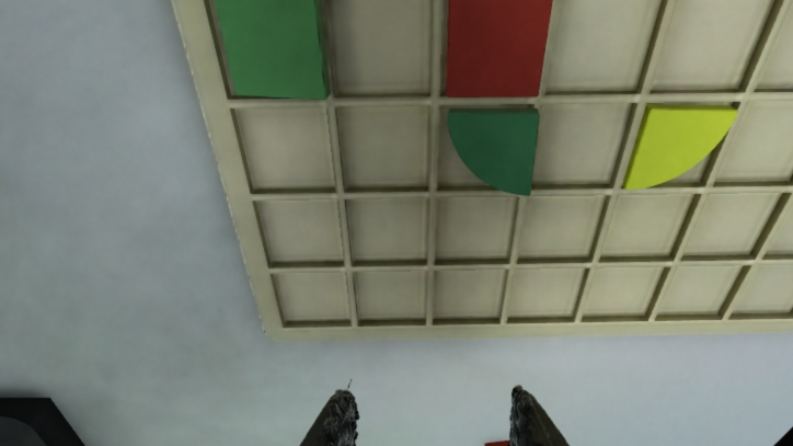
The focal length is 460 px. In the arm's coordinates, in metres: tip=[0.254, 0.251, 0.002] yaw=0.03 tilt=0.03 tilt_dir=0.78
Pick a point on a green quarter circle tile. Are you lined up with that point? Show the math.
Green quarter circle tile: at (503, 151)
Where the gripper would land: (424, 255)
Offset right in the image ≈ 0.023 m
Offset up in the image ≈ 0.042 m
Image right, in the arm's axes = (cos(yaw), sin(yaw)) = (cos(0.03), sin(0.03)) = (1.000, 0.030)
Image up, in the arm's axes = (-sin(yaw), cos(yaw)) = (-0.030, 1.000)
Move = offset right × image right + offset up × image up = 0.023 × (1.000, 0.030) + 0.042 × (-0.030, 1.000) = (0.022, 0.043) m
Target = tip + move = (0.254, 0.251) + (0.022, 0.043) = (0.276, 0.294) m
Distance to move = √(0.022² + 0.043²) = 0.048 m
Lined up (within 0.02 m)? 0.048 ≥ 0.02, so no
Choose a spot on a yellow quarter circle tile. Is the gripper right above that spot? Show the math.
Yellow quarter circle tile: at (659, 158)
Where the gripper would land: (424, 255)
Offset right in the image ≈ 0.072 m
Offset up in the image ≈ 0.039 m
Image right, in the arm's axes = (cos(yaw), sin(yaw)) = (cos(0.03), sin(0.03)) = (1.000, 0.030)
Image up, in the arm's axes = (-sin(yaw), cos(yaw)) = (-0.030, 1.000)
Move = offset right × image right + offset up × image up = 0.072 × (1.000, 0.030) + 0.039 × (-0.030, 1.000) = (0.071, 0.041) m
Target = tip + move = (0.254, 0.251) + (0.071, 0.041) = (0.325, 0.292) m
Distance to move = √(0.071² + 0.041²) = 0.082 m
Lined up (within 0.02 m)? 0.082 ≥ 0.02, so no
